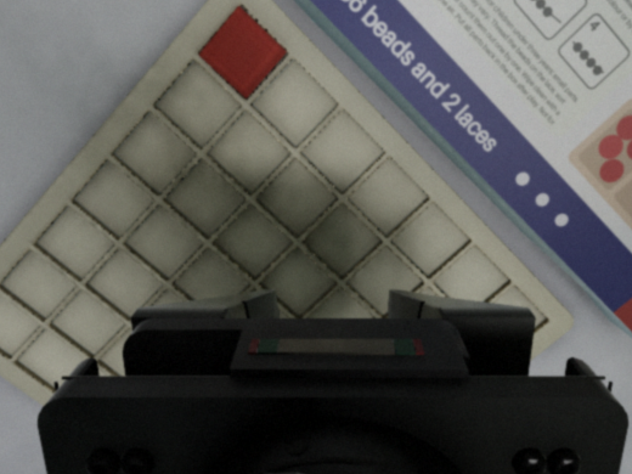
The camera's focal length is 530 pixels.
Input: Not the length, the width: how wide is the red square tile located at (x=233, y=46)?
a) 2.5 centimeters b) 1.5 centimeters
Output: a
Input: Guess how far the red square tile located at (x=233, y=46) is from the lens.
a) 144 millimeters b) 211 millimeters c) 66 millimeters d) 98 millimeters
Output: b
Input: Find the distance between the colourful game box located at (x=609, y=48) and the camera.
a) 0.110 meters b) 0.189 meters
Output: b
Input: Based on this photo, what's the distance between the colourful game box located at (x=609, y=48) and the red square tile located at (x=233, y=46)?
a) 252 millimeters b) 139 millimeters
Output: b
